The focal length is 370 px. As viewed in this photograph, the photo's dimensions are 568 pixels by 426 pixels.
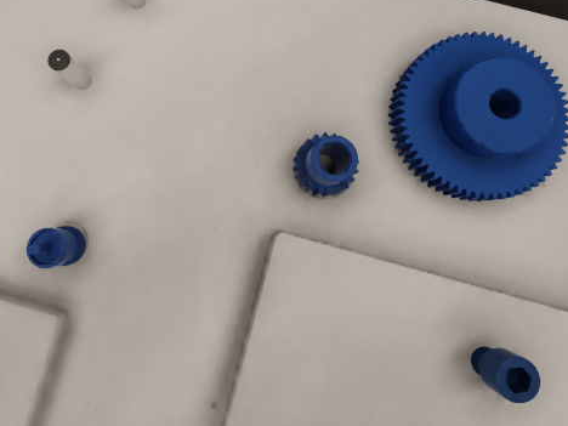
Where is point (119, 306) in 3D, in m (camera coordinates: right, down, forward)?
(-0.063, 0.032, 0.133)

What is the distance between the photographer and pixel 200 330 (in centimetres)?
13.7

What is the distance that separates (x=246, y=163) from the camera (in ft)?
0.461

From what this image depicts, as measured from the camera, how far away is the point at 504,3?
6.37 inches

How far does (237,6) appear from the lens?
0.463 feet

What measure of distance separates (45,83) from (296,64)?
0.326 ft

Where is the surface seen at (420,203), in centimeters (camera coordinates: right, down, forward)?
(4.8, -0.6, 14.9)

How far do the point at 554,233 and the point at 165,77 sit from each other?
15.9 cm

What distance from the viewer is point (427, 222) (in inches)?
5.85

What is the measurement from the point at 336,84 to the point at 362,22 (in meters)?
0.028

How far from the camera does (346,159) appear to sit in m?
0.129

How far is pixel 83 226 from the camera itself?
0.433 ft

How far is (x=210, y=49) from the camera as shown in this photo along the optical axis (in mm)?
139

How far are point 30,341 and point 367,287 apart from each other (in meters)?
0.115
